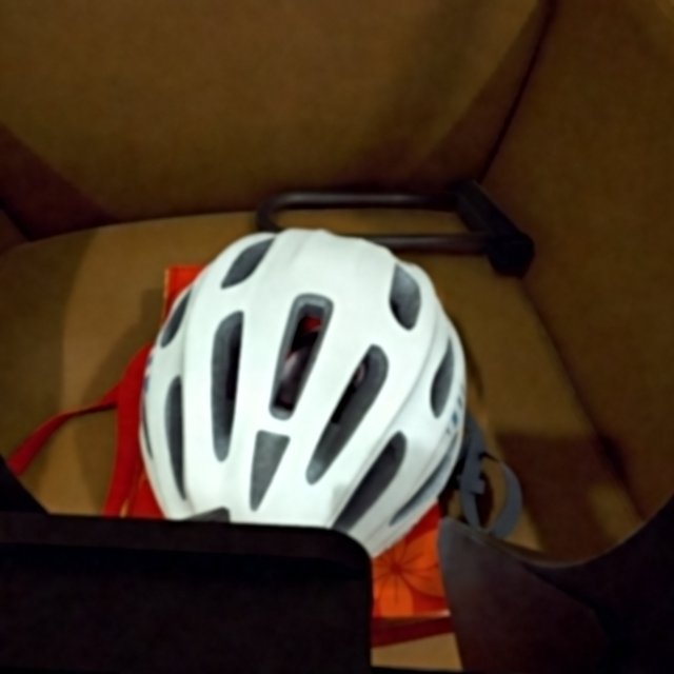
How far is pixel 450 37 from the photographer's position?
456 millimetres

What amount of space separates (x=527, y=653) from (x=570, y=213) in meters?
0.455

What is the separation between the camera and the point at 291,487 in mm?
248

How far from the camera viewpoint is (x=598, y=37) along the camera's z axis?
1.351 ft

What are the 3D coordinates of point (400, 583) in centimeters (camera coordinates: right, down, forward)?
(4.2, 16.1, 32.8)

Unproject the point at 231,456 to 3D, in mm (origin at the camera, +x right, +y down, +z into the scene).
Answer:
(-53, 60, 252)

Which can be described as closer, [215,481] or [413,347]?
[215,481]

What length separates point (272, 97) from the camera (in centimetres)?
46.7

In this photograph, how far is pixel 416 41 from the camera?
1.489 ft

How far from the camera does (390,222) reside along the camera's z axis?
560mm

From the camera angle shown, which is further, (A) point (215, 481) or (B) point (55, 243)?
(B) point (55, 243)

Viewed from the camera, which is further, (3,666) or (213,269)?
(213,269)

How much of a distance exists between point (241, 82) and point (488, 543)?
1.488 ft

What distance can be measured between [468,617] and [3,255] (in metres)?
0.578

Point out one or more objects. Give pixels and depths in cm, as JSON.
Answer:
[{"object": "white helmet", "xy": [413, 456], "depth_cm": 27.1}, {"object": "dark u-shaped bar", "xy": [473, 213], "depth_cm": 55.9}]

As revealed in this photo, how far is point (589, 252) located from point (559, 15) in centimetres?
21.9

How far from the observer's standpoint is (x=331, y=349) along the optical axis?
0.879 ft

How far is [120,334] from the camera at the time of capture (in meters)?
0.456
